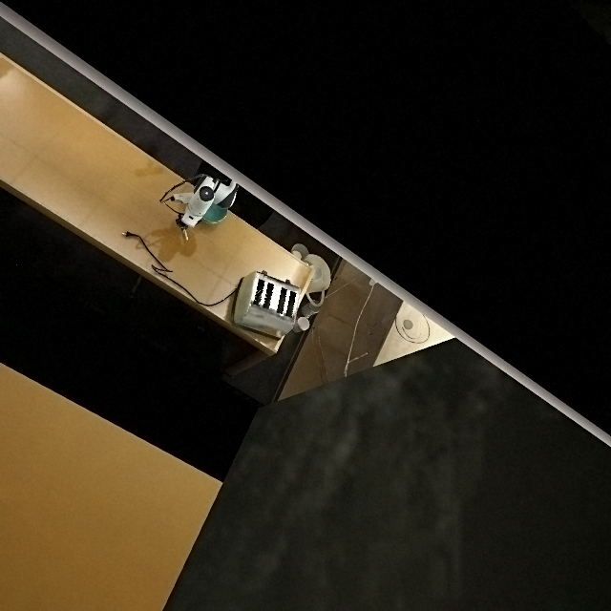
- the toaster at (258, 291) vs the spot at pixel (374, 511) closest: the spot at pixel (374, 511)
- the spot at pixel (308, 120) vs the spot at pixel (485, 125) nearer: the spot at pixel (308, 120)
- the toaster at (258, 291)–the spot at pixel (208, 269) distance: 0.27 m
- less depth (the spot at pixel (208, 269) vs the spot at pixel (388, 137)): the spot at pixel (388, 137)
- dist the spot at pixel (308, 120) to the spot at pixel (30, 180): 1.94 m
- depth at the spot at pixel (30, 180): 2.50 m
